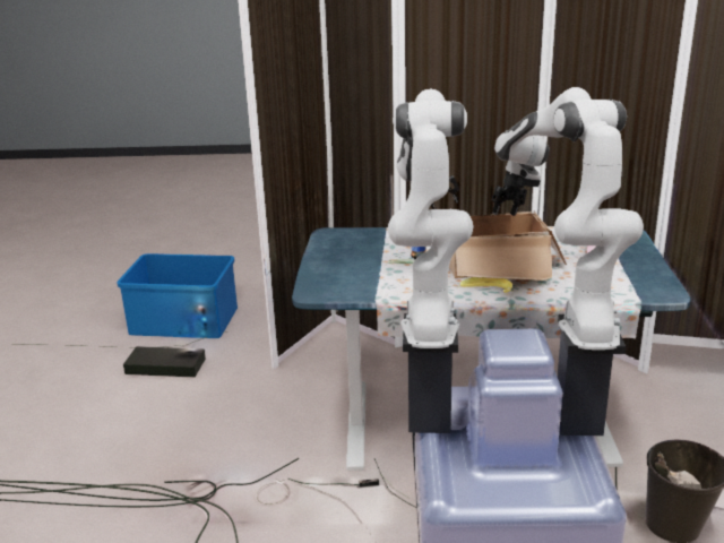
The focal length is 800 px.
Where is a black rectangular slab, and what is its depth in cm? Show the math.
Position in the image: (172, 359)
Edges: (125, 360), (202, 363)
Size in the image = √((202 - 125)² + (363 - 360)²) = 77 px
Physical size ≈ 36.4 cm
Depth = focal length × physical size / size in the image = 800 × 36.4 / 77 = 378.2 cm
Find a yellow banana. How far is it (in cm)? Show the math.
Position in the image: (507, 285)
Edges: (465, 280), (512, 286)
Size in the image = √((512 - 465)² + (286 - 280)²) = 47 px
Physical size ≈ 16.7 cm
Depth = focal length × physical size / size in the image = 800 × 16.7 / 47 = 284.3 cm
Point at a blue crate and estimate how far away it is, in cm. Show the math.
Position in the image: (184, 296)
Edges: (121, 294), (236, 297)
Size in the image = √((236 - 121)² + (297 - 294)²) = 115 px
Physical size ≈ 59.6 cm
Depth = focal length × physical size / size in the image = 800 × 59.6 / 115 = 414.6 cm
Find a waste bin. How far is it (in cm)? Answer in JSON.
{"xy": [674, 514], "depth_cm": 267.3}
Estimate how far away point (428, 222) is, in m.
2.395
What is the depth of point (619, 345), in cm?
242.1
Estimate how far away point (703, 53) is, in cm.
308.5
